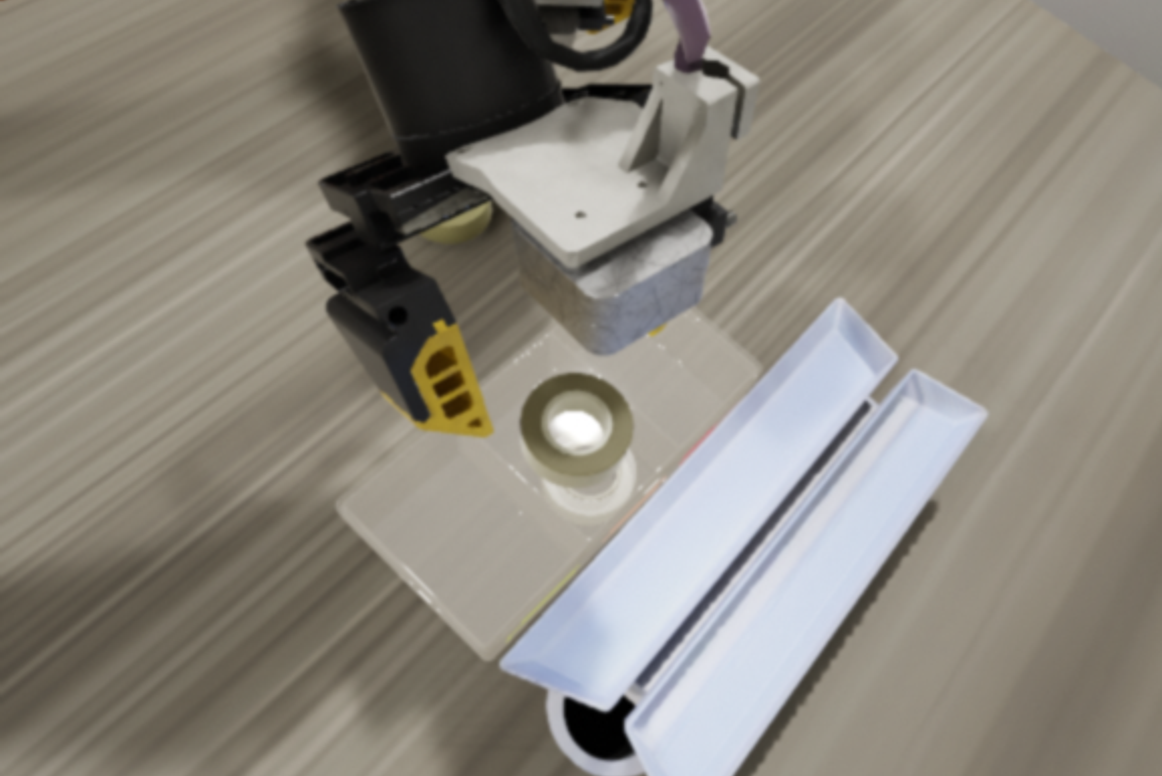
Operator: From this photo, how wide is the olive tape roll at pixel (599,398)?
A. 36 mm
B. 54 mm
Robot: B.
